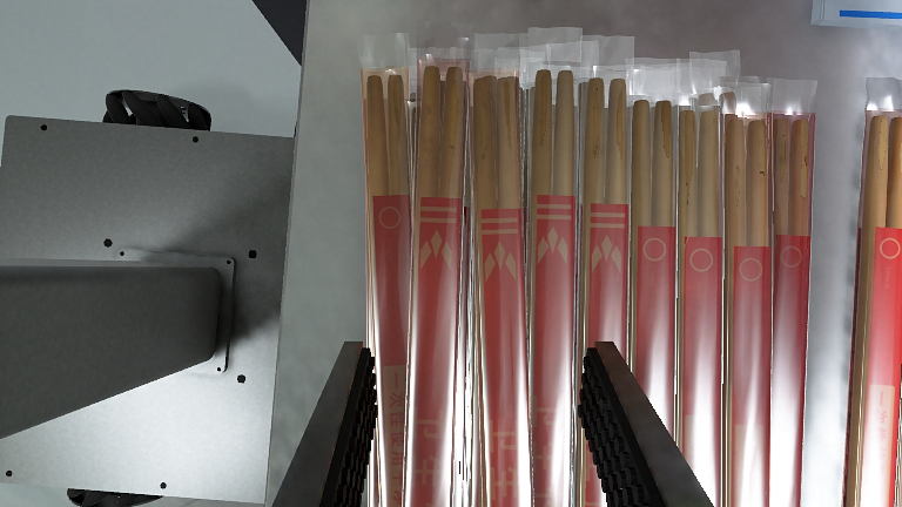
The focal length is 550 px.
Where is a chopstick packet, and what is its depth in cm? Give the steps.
Location: (740, 352)
Edges: (723, 291), (772, 291)
Apparent size = 772 - 723 = 49 px
True size ≈ 1.3 cm
Depth = focal length × true size / apparent size = 550 × 1.3 / 49 = 14.6 cm
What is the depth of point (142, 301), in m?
0.610
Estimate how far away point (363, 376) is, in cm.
12.2
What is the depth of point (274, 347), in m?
0.825
